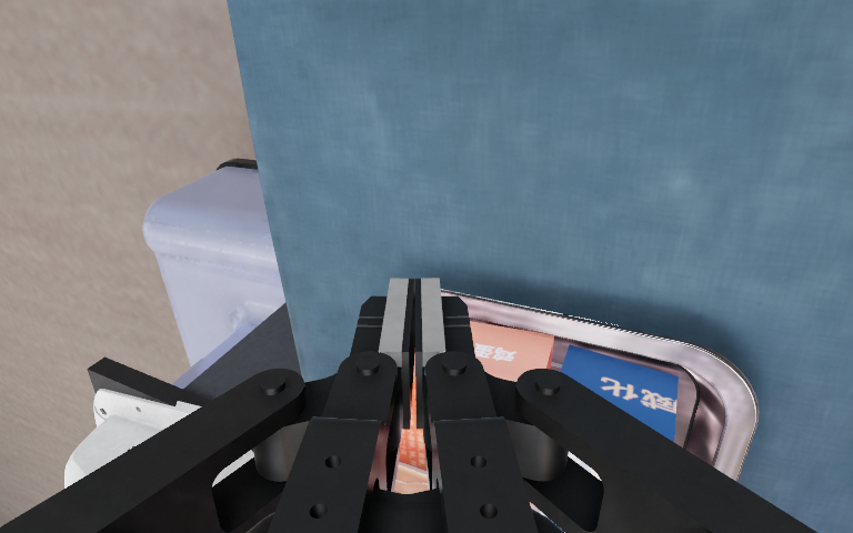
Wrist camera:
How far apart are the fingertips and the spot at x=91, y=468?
That's about 389 mm.
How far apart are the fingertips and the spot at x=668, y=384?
That's about 156 mm.
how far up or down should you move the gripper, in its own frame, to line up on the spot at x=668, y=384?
You'd move 80 mm down.
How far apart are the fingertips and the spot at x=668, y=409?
That's about 146 mm.
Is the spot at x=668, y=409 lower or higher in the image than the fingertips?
The spot at x=668, y=409 is lower in the image.
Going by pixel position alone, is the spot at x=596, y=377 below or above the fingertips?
The spot at x=596, y=377 appears below the fingertips in the 2D image.
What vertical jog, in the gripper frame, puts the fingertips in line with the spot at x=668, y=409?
Move the gripper 81 mm down.
